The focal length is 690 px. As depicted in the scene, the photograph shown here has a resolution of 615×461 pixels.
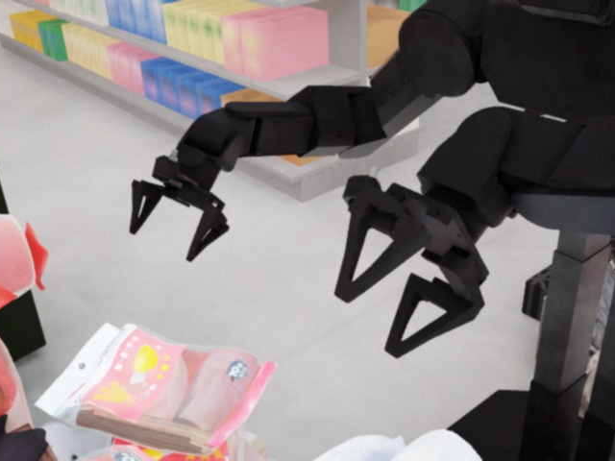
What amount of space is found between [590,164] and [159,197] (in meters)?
0.721

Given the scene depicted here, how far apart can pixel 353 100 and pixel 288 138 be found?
152 millimetres

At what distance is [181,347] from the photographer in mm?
858

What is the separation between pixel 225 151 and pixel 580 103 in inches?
19.12

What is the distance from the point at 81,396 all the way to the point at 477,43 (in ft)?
2.077

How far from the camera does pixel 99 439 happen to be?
2.983 feet

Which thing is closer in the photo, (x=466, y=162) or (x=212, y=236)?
(x=466, y=162)

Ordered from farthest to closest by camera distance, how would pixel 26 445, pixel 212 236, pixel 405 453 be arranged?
pixel 212 236 → pixel 26 445 → pixel 405 453

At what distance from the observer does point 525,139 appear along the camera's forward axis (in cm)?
53.5

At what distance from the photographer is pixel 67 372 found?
88.6cm

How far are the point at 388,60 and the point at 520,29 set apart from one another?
27.0cm

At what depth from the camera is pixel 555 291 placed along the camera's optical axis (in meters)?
1.011

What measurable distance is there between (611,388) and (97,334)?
0.731 m

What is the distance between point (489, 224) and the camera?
54.0 centimetres

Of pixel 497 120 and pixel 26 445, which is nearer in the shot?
pixel 497 120

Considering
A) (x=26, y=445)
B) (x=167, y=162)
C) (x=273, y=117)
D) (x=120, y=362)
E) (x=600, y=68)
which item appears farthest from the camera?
(x=273, y=117)

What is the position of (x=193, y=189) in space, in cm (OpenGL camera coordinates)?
(-16.3, 5.9, -98.1)

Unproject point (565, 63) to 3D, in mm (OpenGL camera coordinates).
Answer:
(274, 177, -735)

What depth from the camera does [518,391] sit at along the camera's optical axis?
5.196ft

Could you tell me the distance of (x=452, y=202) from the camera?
21.13 inches

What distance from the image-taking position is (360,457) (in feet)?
2.058

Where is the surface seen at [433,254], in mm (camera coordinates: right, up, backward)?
(111, -22, -605)

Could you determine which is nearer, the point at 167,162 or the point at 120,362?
the point at 120,362
